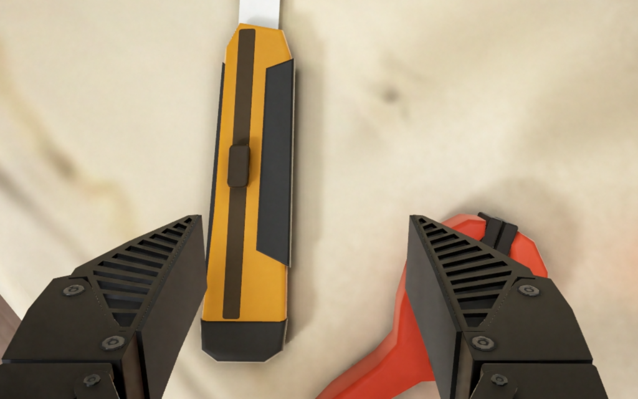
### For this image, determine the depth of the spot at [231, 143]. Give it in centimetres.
22.8

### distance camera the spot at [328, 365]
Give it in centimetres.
23.2

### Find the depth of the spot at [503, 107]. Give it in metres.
0.232

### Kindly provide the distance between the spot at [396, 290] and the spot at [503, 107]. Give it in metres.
0.089

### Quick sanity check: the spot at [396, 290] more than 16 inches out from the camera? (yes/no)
no

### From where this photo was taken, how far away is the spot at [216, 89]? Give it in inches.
9.6

